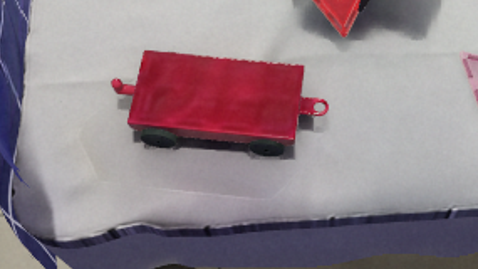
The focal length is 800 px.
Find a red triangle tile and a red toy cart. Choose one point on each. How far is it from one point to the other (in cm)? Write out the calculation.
Red triangle tile: pixel (339, 12), depth ≈ 76.6 cm
Red toy cart: pixel (205, 84), depth ≈ 73.1 cm
Offset across the image ≈ 14.3 cm
Depth offset = 76.6 − 73.1 = 3.5 cm
Total distance = √(offset across the image² + depth offset²) = √(14.3² + 3.5²) = 14.7 cm
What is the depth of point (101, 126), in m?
0.759
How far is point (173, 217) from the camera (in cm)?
71.9
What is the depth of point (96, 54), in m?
0.794
